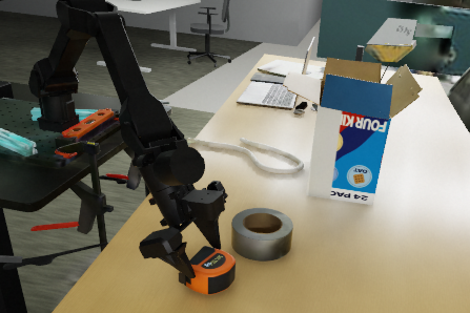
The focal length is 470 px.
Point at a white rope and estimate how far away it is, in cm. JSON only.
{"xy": [300, 165], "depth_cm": 128.6}
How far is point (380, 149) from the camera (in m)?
1.086
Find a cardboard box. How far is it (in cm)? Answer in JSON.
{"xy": [360, 107], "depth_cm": 104.6}
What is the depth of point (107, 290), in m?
0.798
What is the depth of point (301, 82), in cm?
117.7
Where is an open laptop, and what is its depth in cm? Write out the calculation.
Position in the image: (250, 97)
Edge pixels: (243, 92), (297, 98)
Size in the image = sqrt((297 - 243)^2 + (98 - 92)^2) = 54 px
Physical size: about 21.7 cm
Depth = focal length * physical size / size in the image = 470 * 21.7 / 54 = 188.9 cm
